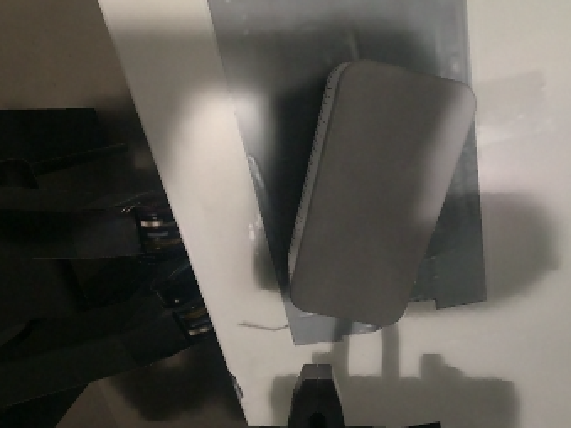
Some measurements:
Please work out how wide the grey container is.

91 mm

Please report the distance between the lens and the grey container.

Approximately 180 mm.

Next: overall length of the grey container.

That's around 159 mm.

